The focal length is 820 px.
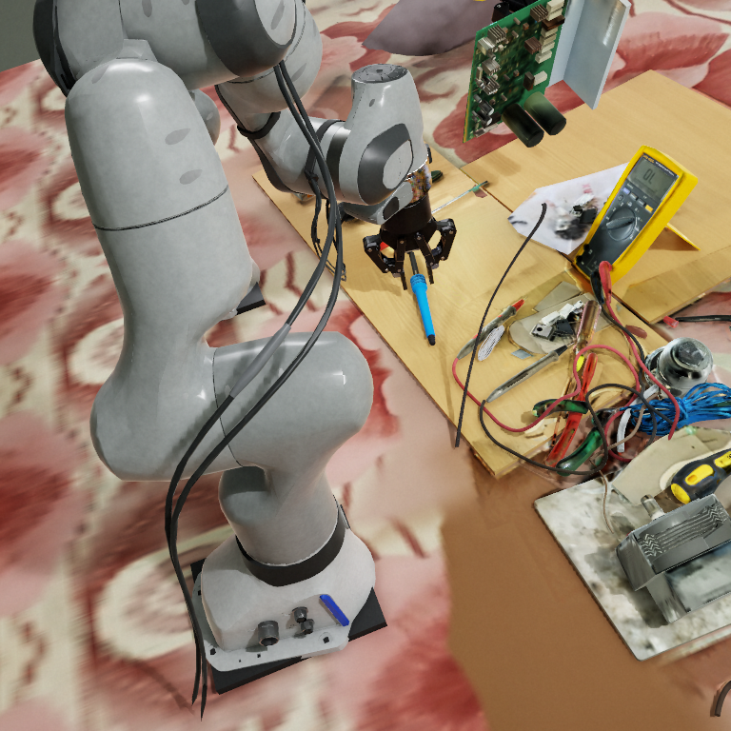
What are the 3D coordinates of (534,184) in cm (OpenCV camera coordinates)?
(29.0, -31.1, 141.3)

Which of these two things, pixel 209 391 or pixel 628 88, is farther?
pixel 628 88

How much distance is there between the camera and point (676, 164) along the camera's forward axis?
1.118 m

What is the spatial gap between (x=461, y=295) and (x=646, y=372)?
1.021 ft

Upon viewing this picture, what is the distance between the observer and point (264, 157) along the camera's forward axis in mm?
1018

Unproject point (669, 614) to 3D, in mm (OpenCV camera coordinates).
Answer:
(317, 259, 858)

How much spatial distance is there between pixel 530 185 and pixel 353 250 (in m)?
0.327

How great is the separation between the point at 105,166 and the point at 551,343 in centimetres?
73.8

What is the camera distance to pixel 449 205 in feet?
4.650

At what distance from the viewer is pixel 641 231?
114.8 centimetres

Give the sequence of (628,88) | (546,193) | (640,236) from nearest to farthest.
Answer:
(640,236)
(546,193)
(628,88)

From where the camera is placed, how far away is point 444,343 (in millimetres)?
1203

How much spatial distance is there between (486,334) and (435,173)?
413 millimetres

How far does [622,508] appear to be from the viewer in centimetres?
97.3

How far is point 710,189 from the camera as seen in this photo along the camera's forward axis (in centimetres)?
131.6

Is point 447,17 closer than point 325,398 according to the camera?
No

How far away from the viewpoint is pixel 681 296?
46.50 inches
